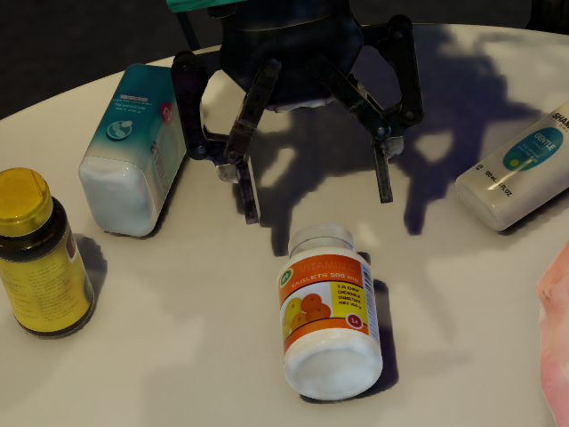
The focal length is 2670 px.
What's the distance between the point at (60, 254) and the white shampoo bottle at (524, 165)? Measure in m. Tell me briefly.
Just about 0.28 m.
Could you estimate how far the white shampoo bottle at (524, 165) is from the camera? Measure in m. Tell me briefly.
That's 1.59 m.
How far would I have to move to get from the point at (530, 305) to the point at (190, 58) in a straight line? Measure in m. Tell me briefly.
Approximately 0.24 m.
In this photo, does the point at (530, 305) lie less than 2.9 m from the point the shot was taken from?
Yes.
